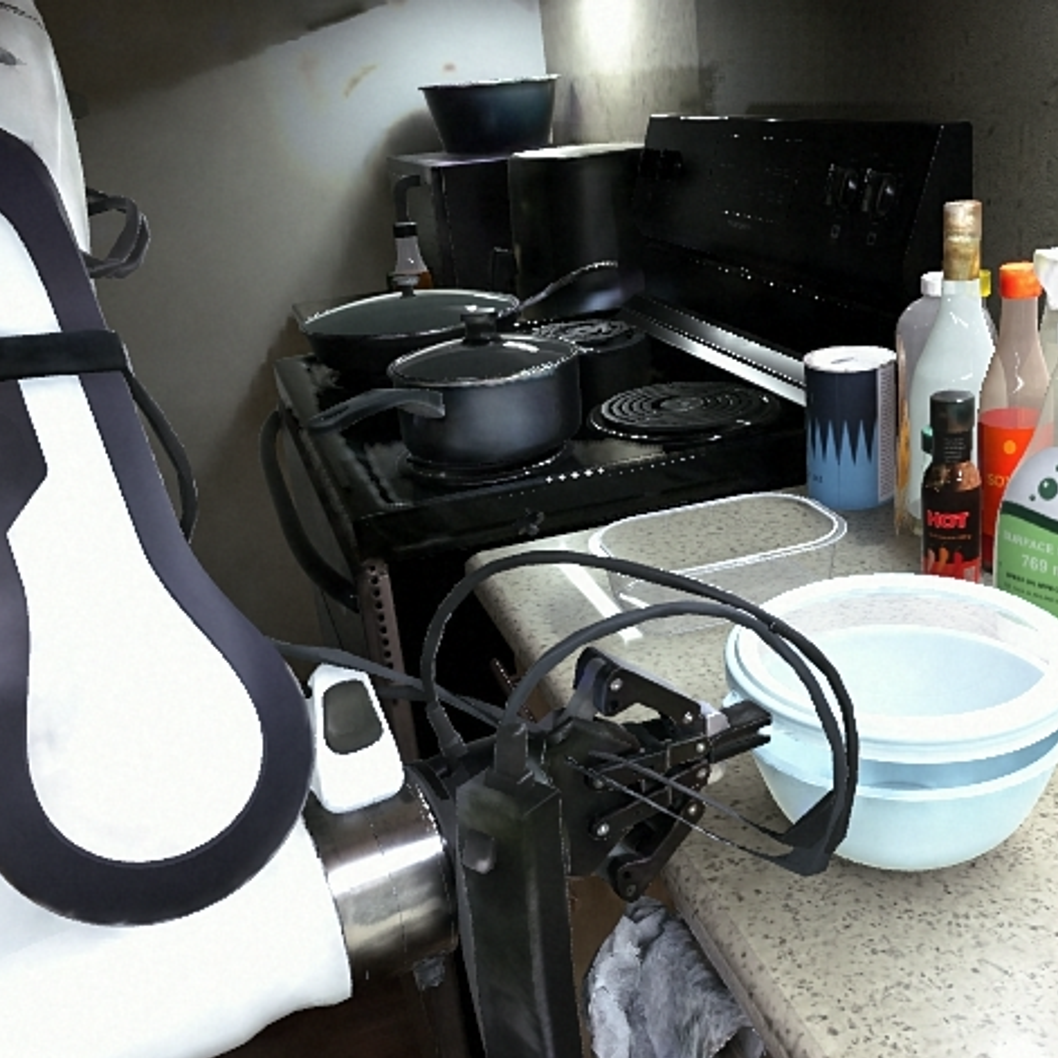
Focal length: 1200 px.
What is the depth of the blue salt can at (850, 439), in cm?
115.6
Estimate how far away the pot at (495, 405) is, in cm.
118.5
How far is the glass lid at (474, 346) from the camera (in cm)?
124.7
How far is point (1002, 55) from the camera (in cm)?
119.2
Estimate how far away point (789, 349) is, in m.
1.48
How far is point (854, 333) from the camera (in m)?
1.32
